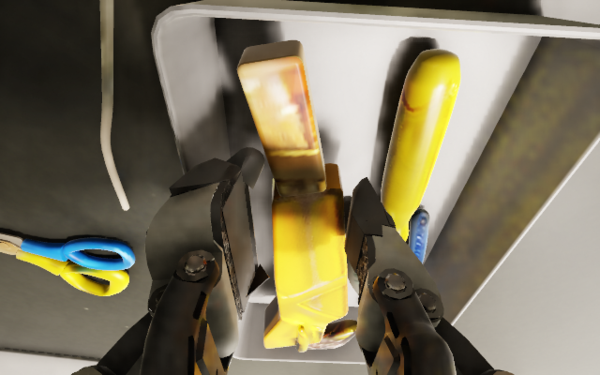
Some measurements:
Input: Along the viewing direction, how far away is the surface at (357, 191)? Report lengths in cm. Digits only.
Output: 11.9
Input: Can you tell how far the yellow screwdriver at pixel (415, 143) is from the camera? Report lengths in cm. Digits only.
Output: 11.7
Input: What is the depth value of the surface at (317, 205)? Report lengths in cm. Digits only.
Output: 11.7
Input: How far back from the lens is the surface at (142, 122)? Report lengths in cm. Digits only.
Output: 13.9
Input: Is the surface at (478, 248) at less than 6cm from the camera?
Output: Nope.
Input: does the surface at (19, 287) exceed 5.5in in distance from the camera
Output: Yep.
